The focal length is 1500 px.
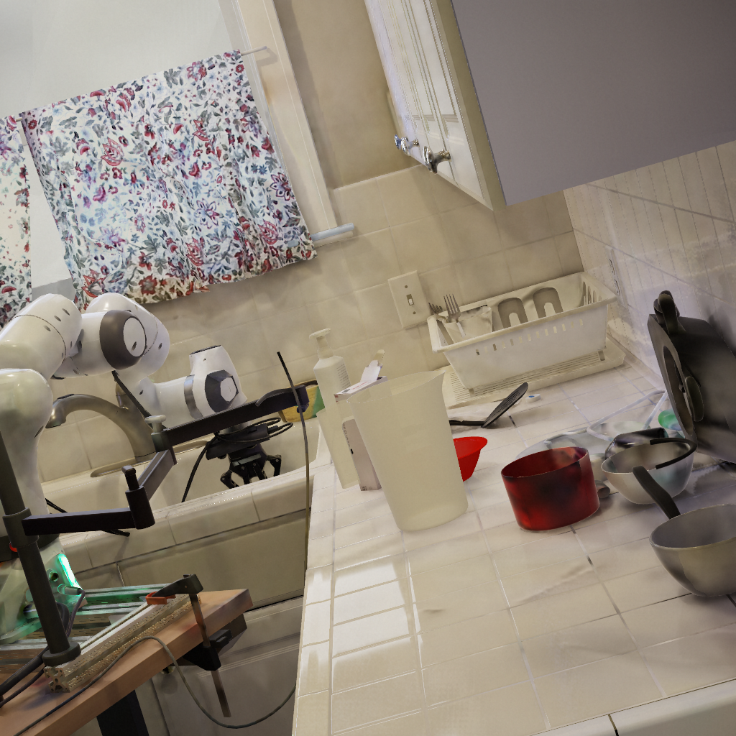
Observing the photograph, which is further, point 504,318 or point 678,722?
point 504,318

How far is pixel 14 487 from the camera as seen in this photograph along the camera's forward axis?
2.059m

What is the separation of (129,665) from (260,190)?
1316 millimetres

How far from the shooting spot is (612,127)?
4.271 ft

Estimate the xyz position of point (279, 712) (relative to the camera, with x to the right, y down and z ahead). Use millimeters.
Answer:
(-163, 632, 2751)

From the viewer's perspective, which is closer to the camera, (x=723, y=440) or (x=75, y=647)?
(x=723, y=440)

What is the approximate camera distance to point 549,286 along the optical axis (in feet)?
10.610

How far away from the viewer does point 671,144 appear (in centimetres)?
130.5

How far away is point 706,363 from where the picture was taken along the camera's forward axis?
193.8cm

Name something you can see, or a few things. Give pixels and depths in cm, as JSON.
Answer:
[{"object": "red pot", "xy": [546, 474], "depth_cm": 194.4}, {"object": "white plastic jug", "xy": [427, 484], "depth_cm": 211.1}, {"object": "white dish rack", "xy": [549, 338], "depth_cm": 286.1}, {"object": "floral curtain", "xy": [233, 171], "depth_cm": 314.3}]

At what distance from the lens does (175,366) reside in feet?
10.780

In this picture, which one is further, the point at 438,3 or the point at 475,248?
the point at 475,248

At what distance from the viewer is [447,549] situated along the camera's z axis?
201.4 centimetres

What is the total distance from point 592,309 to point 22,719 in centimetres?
133.7

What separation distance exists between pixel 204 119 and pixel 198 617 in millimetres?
1285

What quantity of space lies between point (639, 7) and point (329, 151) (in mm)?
1968

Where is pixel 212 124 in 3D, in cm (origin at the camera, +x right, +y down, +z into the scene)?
(-32.6, -50.9, 314.2)

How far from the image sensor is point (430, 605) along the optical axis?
1810 millimetres
